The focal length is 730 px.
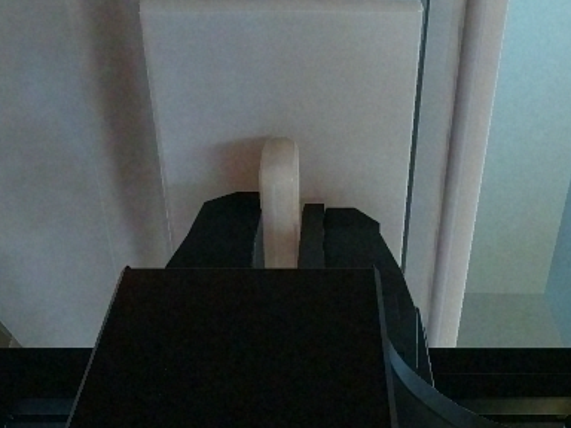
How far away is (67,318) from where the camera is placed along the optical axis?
224 mm

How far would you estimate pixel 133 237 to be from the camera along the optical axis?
0.689ft

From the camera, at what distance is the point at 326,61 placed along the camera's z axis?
13.2 cm

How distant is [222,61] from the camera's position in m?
0.133

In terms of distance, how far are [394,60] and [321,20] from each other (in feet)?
0.050

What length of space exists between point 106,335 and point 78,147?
12.7 cm

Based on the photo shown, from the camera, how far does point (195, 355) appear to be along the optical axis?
6.7cm

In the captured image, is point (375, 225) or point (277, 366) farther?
point (375, 225)

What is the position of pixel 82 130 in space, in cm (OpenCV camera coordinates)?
(-5.1, -2.1, 18.5)

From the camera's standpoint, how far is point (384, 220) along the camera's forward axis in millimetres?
152

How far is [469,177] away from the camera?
0.678 ft

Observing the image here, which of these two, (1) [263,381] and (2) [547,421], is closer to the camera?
(1) [263,381]

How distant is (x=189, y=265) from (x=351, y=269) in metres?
0.051

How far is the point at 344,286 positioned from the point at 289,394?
15 mm

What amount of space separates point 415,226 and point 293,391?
0.534 feet

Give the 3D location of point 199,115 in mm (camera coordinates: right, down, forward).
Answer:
(-16, -19, 140)

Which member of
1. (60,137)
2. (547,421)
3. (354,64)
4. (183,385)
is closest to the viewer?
(183,385)

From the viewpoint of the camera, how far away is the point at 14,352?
11.9 cm

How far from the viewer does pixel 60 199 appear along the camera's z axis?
19.8 centimetres

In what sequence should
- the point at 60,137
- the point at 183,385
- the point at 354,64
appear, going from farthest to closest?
the point at 60,137
the point at 354,64
the point at 183,385

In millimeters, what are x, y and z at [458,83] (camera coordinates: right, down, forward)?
(46, -35, 193)

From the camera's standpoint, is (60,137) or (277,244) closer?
(277,244)
